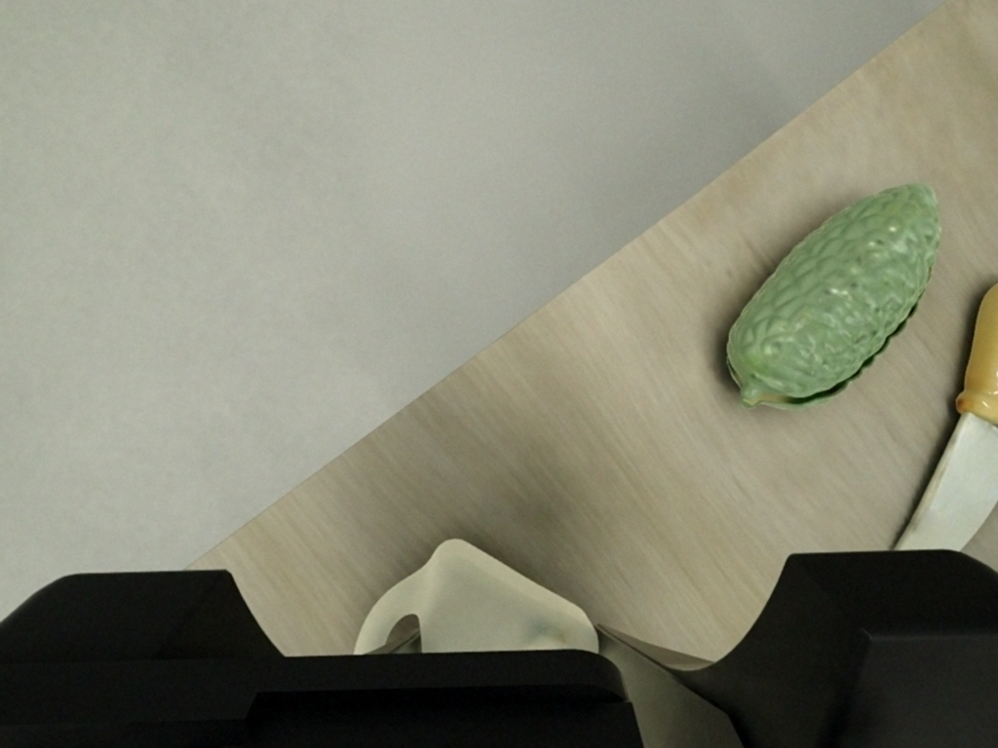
### In the wrist camera image, what side-to-side and up-down translation aligns the tool tip with the green toy vegetable seen at (877, 244), in centimeters? Format: JSON Use signs: + is right and up.
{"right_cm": 11.5, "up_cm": 11.5}

### Suppose you drive the end effector forward by 7 cm. Would you still come up short of the green toy vegetable seen at (877, 244)? Format: JSON
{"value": false}

